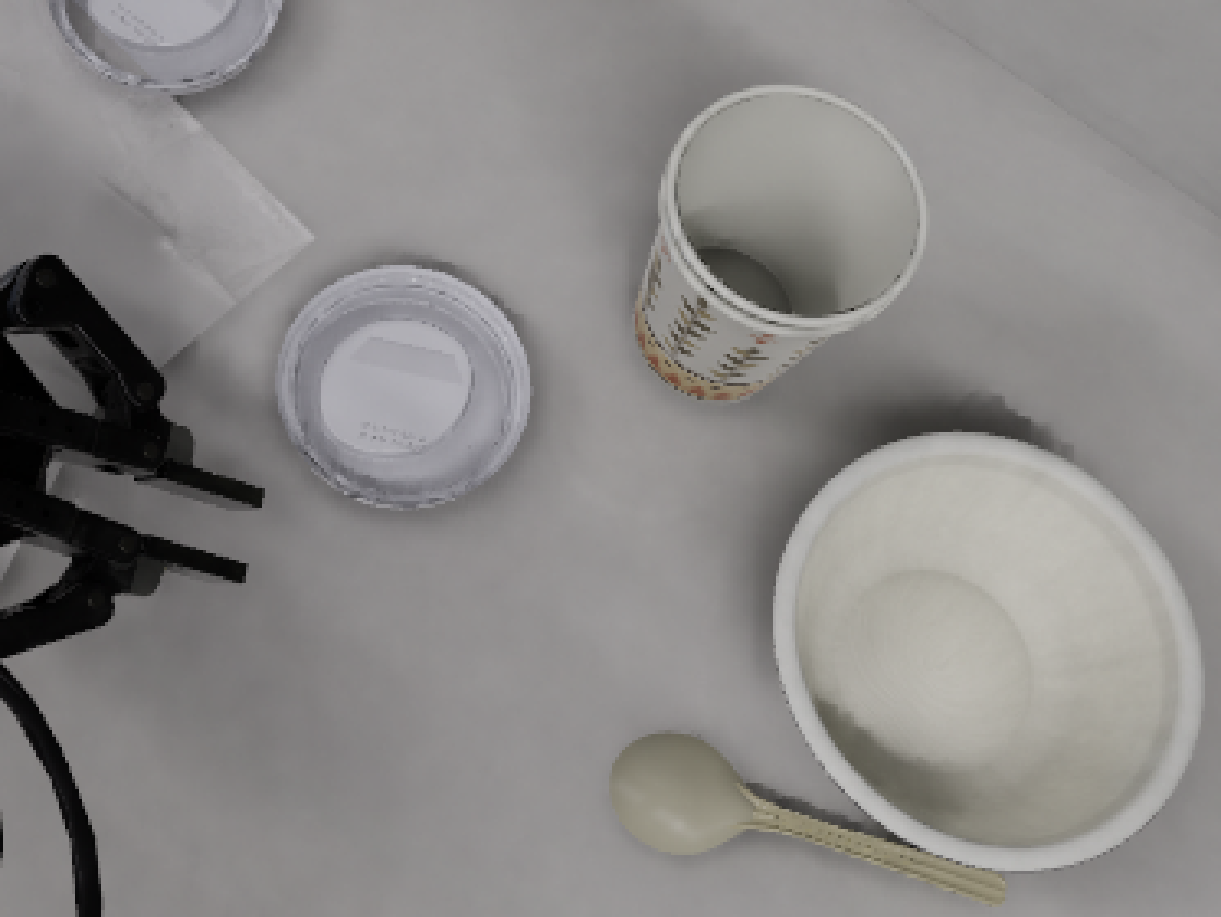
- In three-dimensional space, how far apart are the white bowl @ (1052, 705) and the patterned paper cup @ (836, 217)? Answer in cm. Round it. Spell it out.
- Twenty centimetres
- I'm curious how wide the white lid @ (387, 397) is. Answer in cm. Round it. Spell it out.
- Ten centimetres
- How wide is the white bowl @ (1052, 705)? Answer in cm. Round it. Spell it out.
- Fifteen centimetres
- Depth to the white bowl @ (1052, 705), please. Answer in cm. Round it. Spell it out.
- Sixty-four centimetres
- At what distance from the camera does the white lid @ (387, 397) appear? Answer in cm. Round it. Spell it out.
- Sixty-five centimetres
